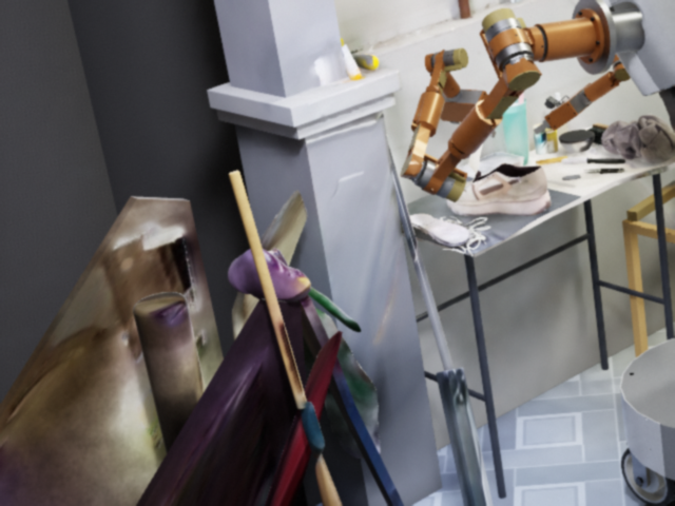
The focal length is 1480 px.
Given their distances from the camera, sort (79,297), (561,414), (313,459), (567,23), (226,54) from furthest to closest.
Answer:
(561,414) → (313,459) → (226,54) → (79,297) → (567,23)

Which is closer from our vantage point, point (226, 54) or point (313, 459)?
point (226, 54)

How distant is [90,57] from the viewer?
4500 millimetres

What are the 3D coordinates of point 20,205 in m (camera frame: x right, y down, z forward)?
(-0.967, -0.146, 4.529)

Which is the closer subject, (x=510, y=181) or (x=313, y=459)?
(x=510, y=181)

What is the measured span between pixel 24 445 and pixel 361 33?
131.1 centimetres

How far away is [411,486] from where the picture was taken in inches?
152.97

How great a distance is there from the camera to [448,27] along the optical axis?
3864 millimetres

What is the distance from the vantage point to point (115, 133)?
14.912 feet

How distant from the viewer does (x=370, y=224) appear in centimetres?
361.9

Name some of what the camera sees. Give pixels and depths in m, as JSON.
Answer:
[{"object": "black round disc", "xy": [573, 140], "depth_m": 4.010}, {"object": "long grey pole", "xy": [454, 395], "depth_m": 3.568}]

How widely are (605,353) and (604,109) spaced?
72.7cm

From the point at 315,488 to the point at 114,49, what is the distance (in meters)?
1.41

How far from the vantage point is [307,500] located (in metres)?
4.07

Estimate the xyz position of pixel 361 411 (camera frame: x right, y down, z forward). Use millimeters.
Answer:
(57, 383, 3581)

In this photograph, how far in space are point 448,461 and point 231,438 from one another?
985 millimetres

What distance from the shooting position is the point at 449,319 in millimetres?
4063

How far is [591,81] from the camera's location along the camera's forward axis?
4.20 m
